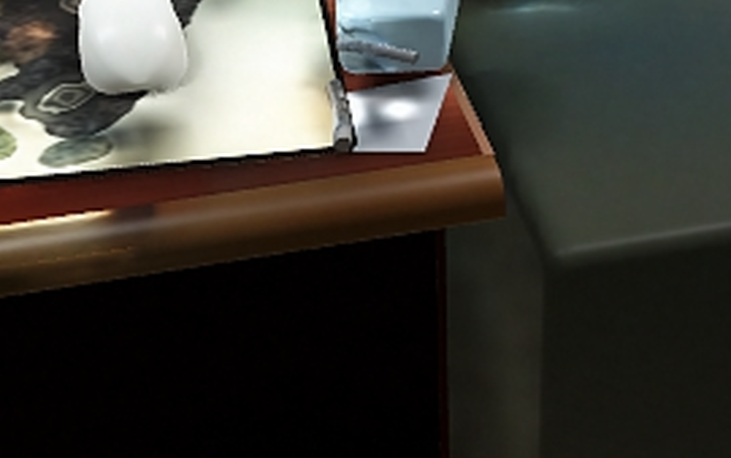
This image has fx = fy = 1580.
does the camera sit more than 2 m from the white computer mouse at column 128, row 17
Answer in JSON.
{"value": false}
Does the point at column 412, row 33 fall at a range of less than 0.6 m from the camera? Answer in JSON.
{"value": false}
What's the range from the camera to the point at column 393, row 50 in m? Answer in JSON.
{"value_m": 0.870}
